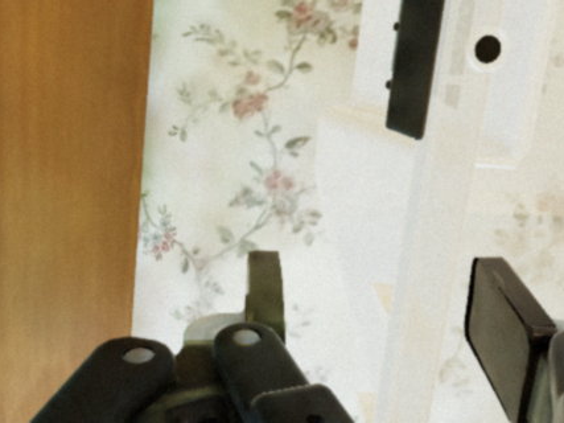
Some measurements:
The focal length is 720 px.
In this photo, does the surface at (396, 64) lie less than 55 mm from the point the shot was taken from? No
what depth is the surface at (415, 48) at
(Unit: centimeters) Approx. 11.4 cm
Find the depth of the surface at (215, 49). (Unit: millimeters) Approx. 425 mm
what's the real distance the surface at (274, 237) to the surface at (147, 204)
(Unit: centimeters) Approx. 8.9 cm
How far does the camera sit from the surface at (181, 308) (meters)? Approx. 0.475 m
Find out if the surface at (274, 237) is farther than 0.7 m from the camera No
